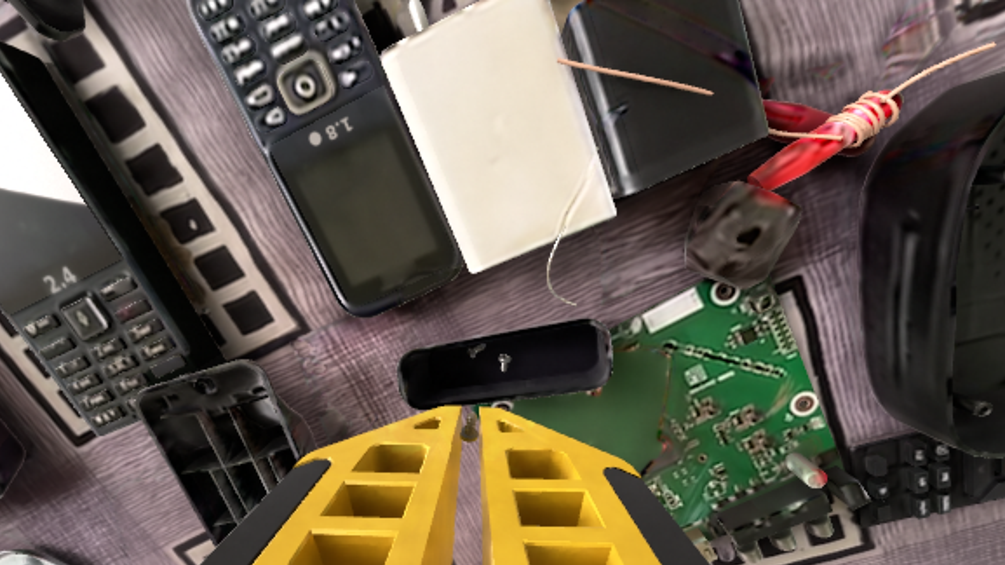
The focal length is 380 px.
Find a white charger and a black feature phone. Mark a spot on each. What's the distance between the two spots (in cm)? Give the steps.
White charger: at (464, 77), depth ≈ 10.7 cm
Black feature phone: at (84, 304), depth ≈ 13.7 cm
Gap in the image plane ≈ 15.1 cm
Depth gap = 13.7 - 10.7 = 3.0 cm
Total distance = sqrt(gap in the image plane^2 + depth gap^2) = sqrt(15.1^2 + 3.0^2) = 15.4 cm
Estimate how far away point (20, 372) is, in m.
0.164
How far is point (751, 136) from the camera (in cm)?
11.0
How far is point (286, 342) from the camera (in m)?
0.158
